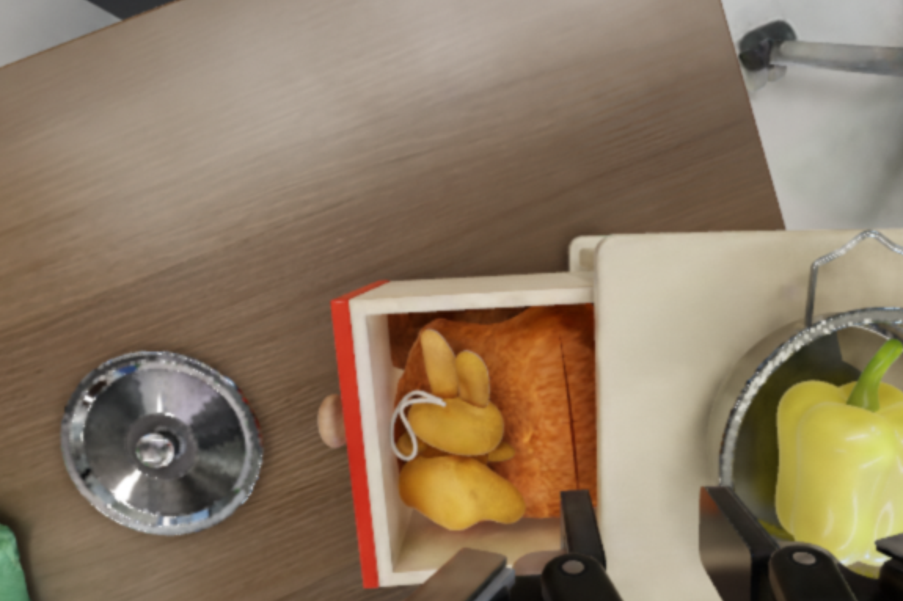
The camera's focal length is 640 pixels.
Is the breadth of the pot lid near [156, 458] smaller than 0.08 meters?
no
